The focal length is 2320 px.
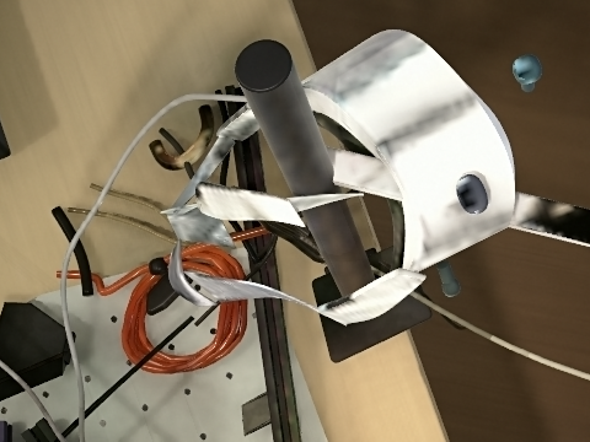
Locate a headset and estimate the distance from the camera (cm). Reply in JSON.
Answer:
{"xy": [457, 139], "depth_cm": 147.7}

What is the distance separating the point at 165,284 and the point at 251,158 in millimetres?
132

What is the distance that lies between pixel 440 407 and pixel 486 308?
0.435 ft

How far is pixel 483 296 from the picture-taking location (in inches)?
111.68

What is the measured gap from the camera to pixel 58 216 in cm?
202.6

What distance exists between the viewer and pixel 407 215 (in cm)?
150.7

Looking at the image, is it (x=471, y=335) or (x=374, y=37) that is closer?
(x=374, y=37)

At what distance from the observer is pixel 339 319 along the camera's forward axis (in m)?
1.567

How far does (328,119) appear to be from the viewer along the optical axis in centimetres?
154.7

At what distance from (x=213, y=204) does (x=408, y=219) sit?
0.142 m

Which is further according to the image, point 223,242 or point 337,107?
point 223,242

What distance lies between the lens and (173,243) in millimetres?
2000

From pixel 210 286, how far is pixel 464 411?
1198mm

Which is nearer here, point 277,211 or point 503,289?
point 277,211

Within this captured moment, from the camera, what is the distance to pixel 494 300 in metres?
2.834

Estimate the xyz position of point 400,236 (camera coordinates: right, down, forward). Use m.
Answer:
(0.069, 0.010, 1.533)

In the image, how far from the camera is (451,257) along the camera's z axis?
2851 mm

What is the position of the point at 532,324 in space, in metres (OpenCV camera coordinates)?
(0.289, 0.126, 2.823)
